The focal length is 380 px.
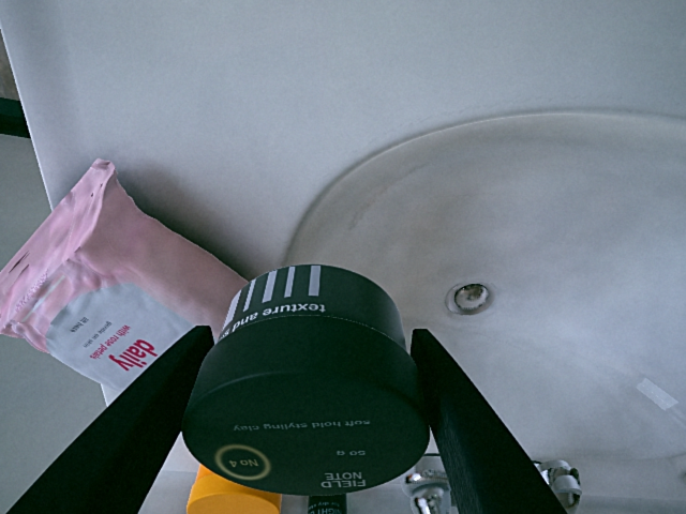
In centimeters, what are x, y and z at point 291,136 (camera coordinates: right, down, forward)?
(-2.3, -5.3, 16.7)

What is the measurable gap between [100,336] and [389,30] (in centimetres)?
18.5

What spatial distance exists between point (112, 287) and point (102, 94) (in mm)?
80

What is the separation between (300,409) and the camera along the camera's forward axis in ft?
0.330

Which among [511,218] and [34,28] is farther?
[511,218]

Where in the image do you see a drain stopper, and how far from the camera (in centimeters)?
[478,297], 40.4 centimeters

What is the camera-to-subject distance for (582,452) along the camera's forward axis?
0.357m

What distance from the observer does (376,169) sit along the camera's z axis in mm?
233

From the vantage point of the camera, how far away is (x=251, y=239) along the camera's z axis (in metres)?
0.199

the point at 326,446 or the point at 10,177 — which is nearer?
the point at 326,446

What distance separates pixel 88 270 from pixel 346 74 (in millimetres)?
135

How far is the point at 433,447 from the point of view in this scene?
1.106 feet

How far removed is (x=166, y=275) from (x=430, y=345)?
0.390 ft

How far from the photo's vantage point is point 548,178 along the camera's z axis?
308 mm

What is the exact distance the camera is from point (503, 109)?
0.537ft

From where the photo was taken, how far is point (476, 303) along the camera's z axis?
409mm

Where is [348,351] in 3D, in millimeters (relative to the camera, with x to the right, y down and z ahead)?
(2, 24, 98)

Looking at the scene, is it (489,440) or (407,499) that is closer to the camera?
(489,440)
